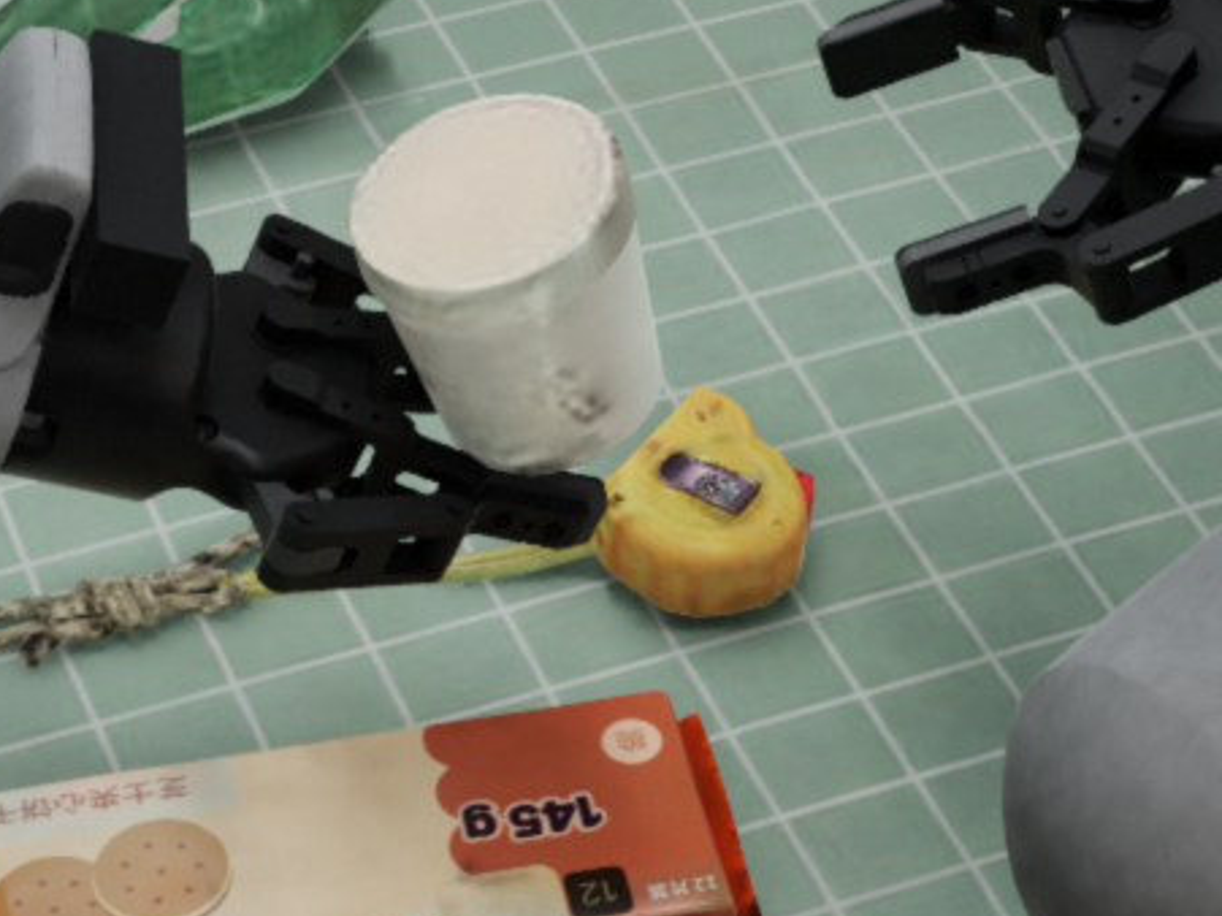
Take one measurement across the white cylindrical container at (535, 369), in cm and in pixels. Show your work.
Real size ≈ 6.5 cm
Endpoints: (434, 406), (655, 326)
Size in the image = √((655 − 434)² + (406 − 326)²) = 235 px
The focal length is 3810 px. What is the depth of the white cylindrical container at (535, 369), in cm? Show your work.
Distance from the camera = focal length × real size ÷ size in the image = 3810 × 6.5 ÷ 235 = 105.4 cm
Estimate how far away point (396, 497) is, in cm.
105.0
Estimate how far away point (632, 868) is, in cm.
113.0
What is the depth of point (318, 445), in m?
1.057
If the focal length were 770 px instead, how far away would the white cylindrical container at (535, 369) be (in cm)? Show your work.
Distance from the camera = focal length × real size ÷ size in the image = 770 × 6.5 ÷ 235 = 21.3 cm
